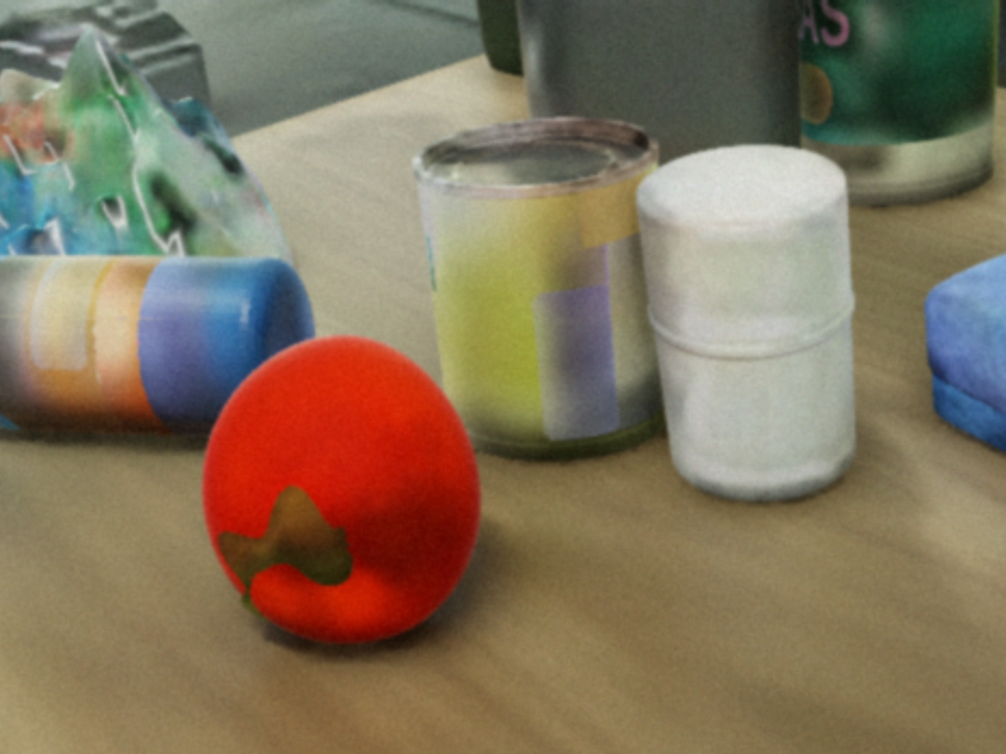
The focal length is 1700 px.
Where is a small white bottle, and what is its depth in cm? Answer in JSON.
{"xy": [748, 273], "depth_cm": 28.1}
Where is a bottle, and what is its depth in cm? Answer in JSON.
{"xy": [65, 327], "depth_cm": 34.4}
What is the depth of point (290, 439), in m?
0.267
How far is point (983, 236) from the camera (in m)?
0.393
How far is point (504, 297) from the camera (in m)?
0.311
